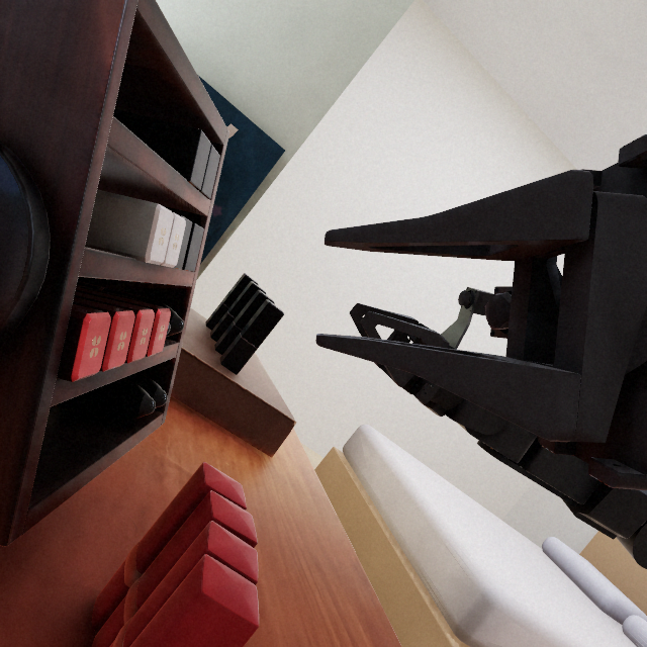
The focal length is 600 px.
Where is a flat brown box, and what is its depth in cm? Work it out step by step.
Pixel: (210, 404)
Opposite edges: (217, 423), (235, 395)
Apparent size = sqrt((235 - 217)^2 + (423 - 395)^2) = 33 px
Actual size: about 3.3 cm
Depth = focal length * actual size / apparent size = 600 * 3.3 / 33 = 60.0 cm
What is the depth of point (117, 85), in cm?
16.4
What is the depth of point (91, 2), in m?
0.16
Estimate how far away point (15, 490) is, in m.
0.16
